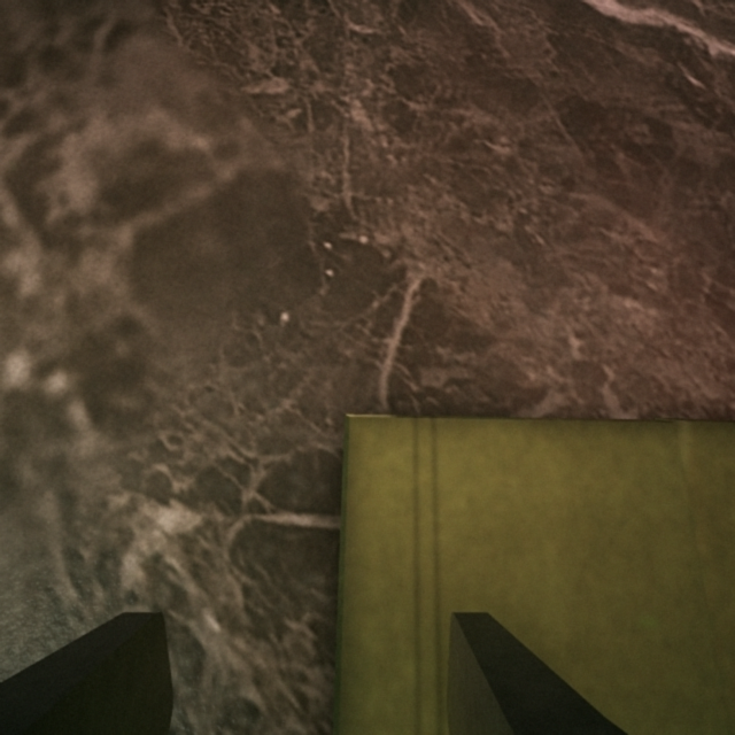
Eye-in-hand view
### Between the spot at pixel x=410, y=650 and the spot at pixel x=479, y=401, what's closest to the camera?
the spot at pixel x=410, y=650

### Could you estimate how far the spot at pixel x=211, y=725 is from the camera? Don't use digits.
eleven centimetres

### Tell me the distance between the camera and the spot at pixel x=254, y=53. Don't use digits.
eighteen centimetres

### How far are the spot at pixel x=308, y=337 and the spot at pixel x=410, y=650 from each other? Don't use digits.
seven centimetres

### How far into the scene is the spot at pixel x=521, y=478, counting from the camera? Don't use digits.
twelve centimetres

### What depth does the camera see the spot at pixel x=333, y=733 at? Don't use digits.
eleven centimetres

### What's the distance from my viewpoint to the spot at pixel x=308, y=337? Don't use digits.
fourteen centimetres

